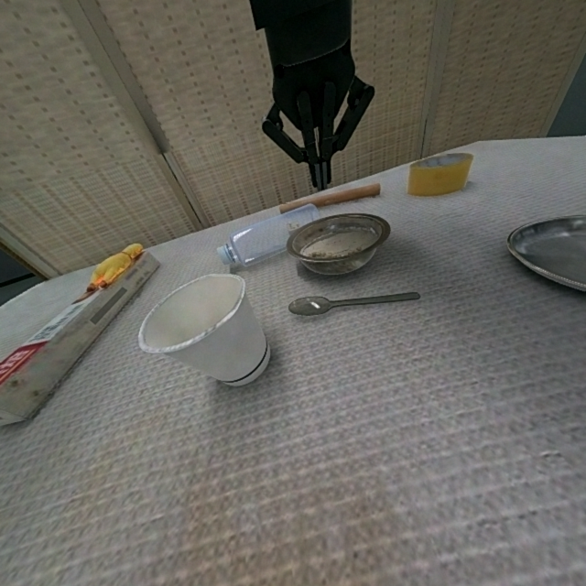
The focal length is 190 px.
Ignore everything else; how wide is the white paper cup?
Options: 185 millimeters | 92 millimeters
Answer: 92 millimeters
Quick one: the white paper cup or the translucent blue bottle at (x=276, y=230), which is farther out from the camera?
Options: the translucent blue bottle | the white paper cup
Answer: the translucent blue bottle
